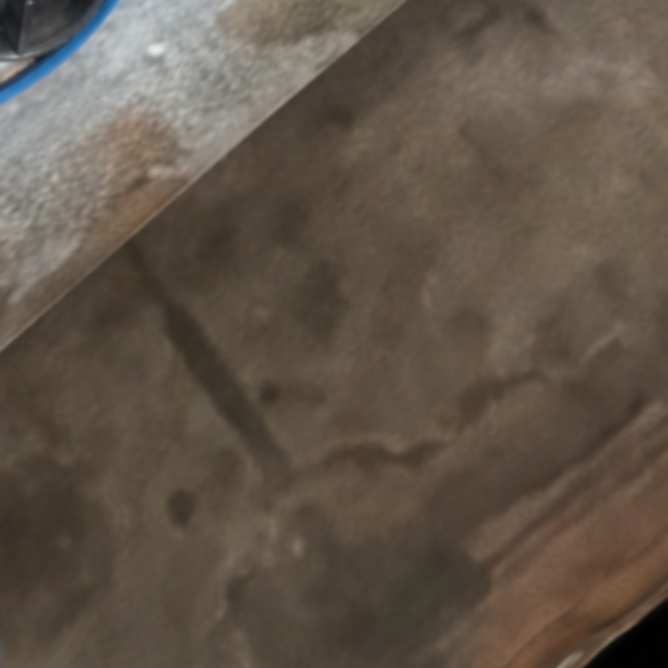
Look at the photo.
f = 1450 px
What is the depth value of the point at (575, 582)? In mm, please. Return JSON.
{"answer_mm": 433}

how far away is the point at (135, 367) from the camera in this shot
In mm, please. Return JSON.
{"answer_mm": 485}

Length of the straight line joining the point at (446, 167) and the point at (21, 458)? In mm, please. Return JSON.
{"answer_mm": 169}

